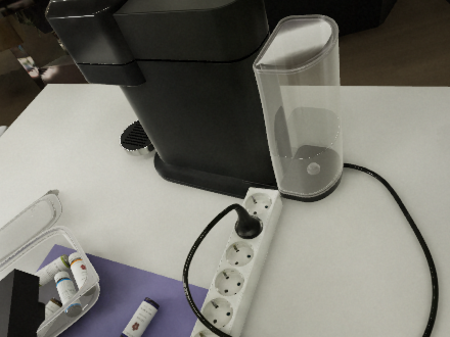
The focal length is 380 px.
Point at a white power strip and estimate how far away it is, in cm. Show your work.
Position in the image: (234, 293)
Edges: (223, 253), (262, 266)
Size in pixels = sqrt((262 - 223)^2 + (266 - 253)^2) = 41 px
Actual size: about 5.7 cm
Depth = focal length * actual size / size in pixels = 380 * 5.7 / 41 = 52.8 cm
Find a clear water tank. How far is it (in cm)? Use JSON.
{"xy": [298, 104], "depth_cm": 42.3}
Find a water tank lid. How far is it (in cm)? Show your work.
Position in the image: (299, 45)
Edges: (266, 42), (333, 42)
Size in pixels = 333 - 266 = 67 px
Actual size: about 7.4 cm
Depth = focal length * actual size / size in pixels = 380 * 7.4 / 67 = 42.0 cm
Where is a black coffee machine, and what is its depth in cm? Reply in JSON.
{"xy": [217, 38], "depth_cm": 41.0}
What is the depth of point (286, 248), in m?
0.53
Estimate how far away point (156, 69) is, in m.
0.50
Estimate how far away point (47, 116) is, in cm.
95.6
